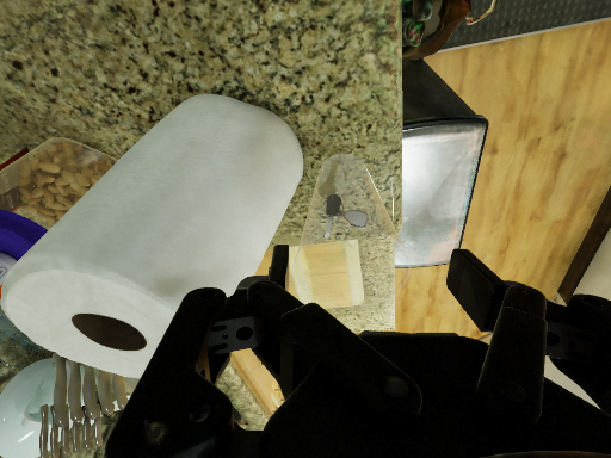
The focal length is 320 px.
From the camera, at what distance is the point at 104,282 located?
179mm

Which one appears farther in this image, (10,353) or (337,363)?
(10,353)

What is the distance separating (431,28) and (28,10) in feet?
3.49

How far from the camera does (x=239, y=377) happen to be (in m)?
1.17

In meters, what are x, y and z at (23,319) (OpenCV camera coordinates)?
(-0.185, 0.059, 0.208)

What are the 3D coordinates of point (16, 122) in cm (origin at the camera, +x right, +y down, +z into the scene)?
(-38.2, -14.1, 41.9)

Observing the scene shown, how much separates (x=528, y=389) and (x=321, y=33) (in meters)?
0.36

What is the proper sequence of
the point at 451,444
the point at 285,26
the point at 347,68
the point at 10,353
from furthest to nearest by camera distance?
the point at 10,353
the point at 347,68
the point at 285,26
the point at 451,444

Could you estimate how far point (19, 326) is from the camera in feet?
0.70

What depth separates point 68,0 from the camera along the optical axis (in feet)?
1.08

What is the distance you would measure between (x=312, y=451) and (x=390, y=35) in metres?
0.38

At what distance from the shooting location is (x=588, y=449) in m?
0.06

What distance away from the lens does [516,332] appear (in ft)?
0.28

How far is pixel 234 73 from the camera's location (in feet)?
1.20

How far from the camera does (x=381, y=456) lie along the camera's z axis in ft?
0.20

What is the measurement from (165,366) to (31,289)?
0.540ft

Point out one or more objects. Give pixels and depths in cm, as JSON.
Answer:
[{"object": "white paper towel roll", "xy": [134, 248], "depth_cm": 19.2}]

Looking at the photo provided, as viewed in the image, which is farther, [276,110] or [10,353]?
[10,353]
